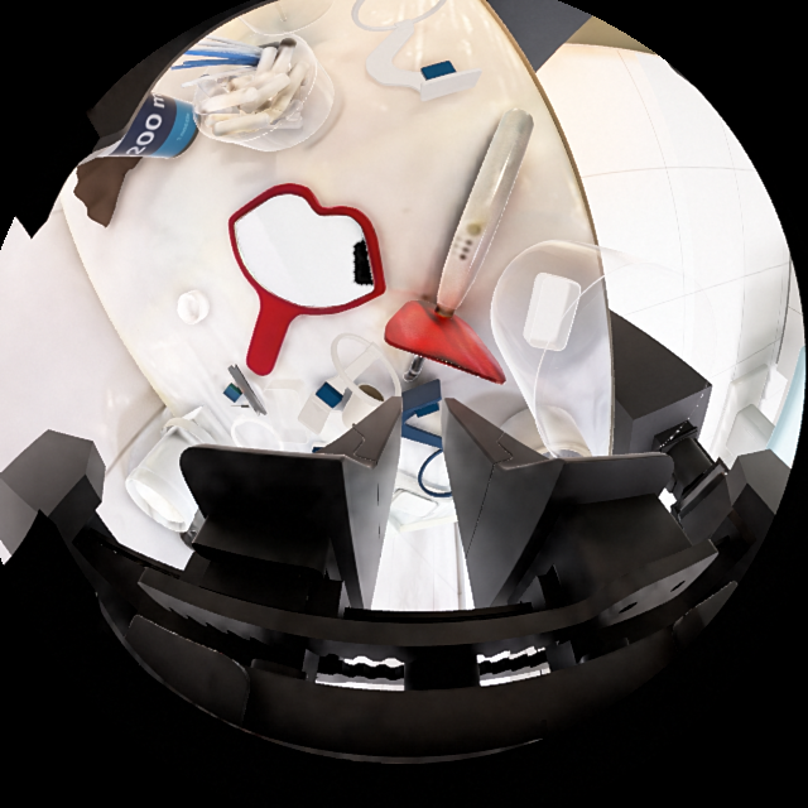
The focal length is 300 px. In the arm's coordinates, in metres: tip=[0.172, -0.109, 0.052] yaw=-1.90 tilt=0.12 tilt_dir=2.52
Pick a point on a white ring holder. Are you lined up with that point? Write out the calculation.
White ring holder: at (436, 83)
Where the gripper would land: (421, 313)
Offset right in the image ≈ 0.002 m
Offset up in the image ≈ 0.160 m
Image right, in the arm's axes = (cos(yaw), sin(yaw)) = (cos(-1.90), sin(-1.90)) = (-0.323, -0.946)
Image up, in the arm's axes = (-sin(yaw), cos(yaw)) = (0.946, -0.323)
Move = offset right × image right + offset up × image up = 0.002 × (-0.323, -0.946) + 0.160 × (0.946, -0.323) = (0.151, -0.054) m
New position = tip + move = (0.172, -0.109) + (0.151, -0.054) = (0.323, -0.163) m
Distance to move = √(0.151² + (-0.054)²) = 0.160 m
Lined up (within 0.02 m)? 0.160 ≥ 0.02, so no
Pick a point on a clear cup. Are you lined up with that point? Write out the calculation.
Clear cup: at (307, 102)
Where the gripper would land: (421, 313)
Offset right in the image ≈ -0.069 m
Offset up in the image ≈ 0.146 m
Image right, in the arm's axes = (cos(yaw), sin(yaw)) = (cos(-1.90), sin(-1.90)) = (-0.323, -0.946)
Image up, in the arm's axes = (-sin(yaw), cos(yaw)) = (0.946, -0.323)
Move = offset right × image right + offset up × image up = -0.069 × (-0.323, -0.946) + 0.146 × (0.946, -0.323) = (0.160, 0.018) m
New position = tip + move = (0.172, -0.109) + (0.160, 0.018) = (0.332, -0.091) m
Distance to move = √(0.160² + 0.018²) = 0.161 m
Lined up (within 0.02 m)? 0.161 ≥ 0.02, so no
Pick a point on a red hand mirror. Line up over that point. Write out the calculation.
Red hand mirror: at (318, 250)
Where the gripper would land: (421, 313)
Offset right in the image ≈ -0.073 m
Offset up in the image ≈ 0.048 m
Image right, in the arm's axes = (cos(yaw), sin(yaw)) = (cos(-1.90), sin(-1.90)) = (-0.323, -0.946)
Image up, in the arm's axes = (-sin(yaw), cos(yaw)) = (0.946, -0.323)
Move = offset right × image right + offset up × image up = -0.073 × (-0.323, -0.946) + 0.048 × (0.946, -0.323) = (0.069, 0.054) m
New position = tip + move = (0.172, -0.109) + (0.069, 0.054) = (0.241, -0.055) m
Distance to move = √(0.069² + 0.054²) = 0.088 m
Lined up before the move (within 0.02 m)? 0.088 ≥ 0.02, so no
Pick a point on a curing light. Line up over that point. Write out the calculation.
Curing light: at (494, 183)
Where the gripper would land: (421, 313)
Offset right in the image ≈ 0.039 m
Offset up in the image ≈ 0.097 m
Image right, in the arm's axes = (cos(yaw), sin(yaw)) = (cos(-1.90), sin(-1.90)) = (-0.323, -0.946)
Image up, in the arm's axes = (-sin(yaw), cos(yaw)) = (0.946, -0.323)
Move = offset right × image right + offset up × image up = 0.039 × (-0.323, -0.946) + 0.097 × (0.946, -0.323) = (0.079, -0.068) m
New position = tip + move = (0.172, -0.109) + (0.079, -0.068) = (0.251, -0.177) m
Distance to move = √(0.079² + (-0.068)²) = 0.104 m
Lined up before the move (within 0.02 m)? 0.104 ≥ 0.02, so no
